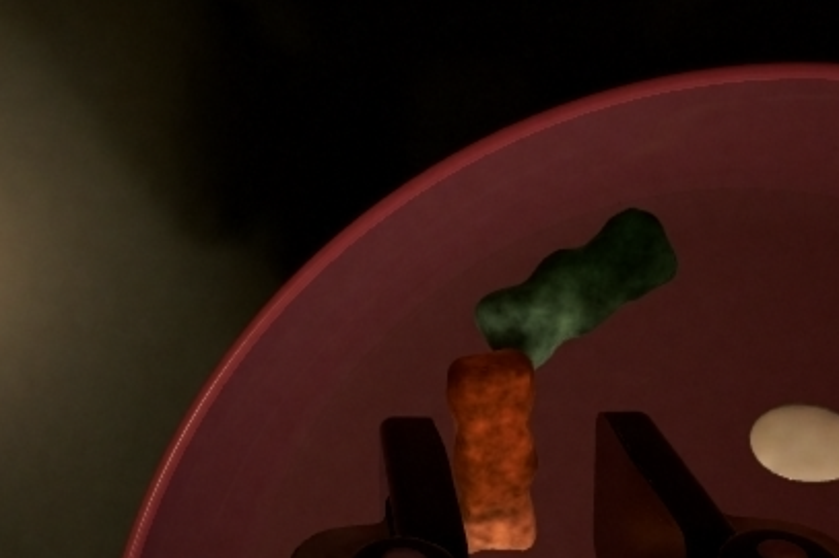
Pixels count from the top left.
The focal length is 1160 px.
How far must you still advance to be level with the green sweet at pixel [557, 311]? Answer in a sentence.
Projected onto the approach axis, the distance from the fingertips to the green sweet at pixel [557, 311] comes to 0.6 centimetres.
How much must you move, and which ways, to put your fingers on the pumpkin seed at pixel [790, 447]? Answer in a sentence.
To bring the fingertips to the pumpkin seed at pixel [790, 447], the gripper must move 4.3 centimetres to the right, 0.1 centimetres up and 0.9 centimetres forward.
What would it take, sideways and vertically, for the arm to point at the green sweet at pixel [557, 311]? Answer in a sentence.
In the plane at right angles to the fingers, the tool must move to align with the green sweet at pixel [557, 311] by 0.7 centimetres to the right and 2.3 centimetres up.
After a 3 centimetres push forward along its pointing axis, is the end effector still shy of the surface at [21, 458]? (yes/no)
no
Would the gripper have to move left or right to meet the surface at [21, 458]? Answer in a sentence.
To line up with the surface at [21, 458], the gripper must shift left.
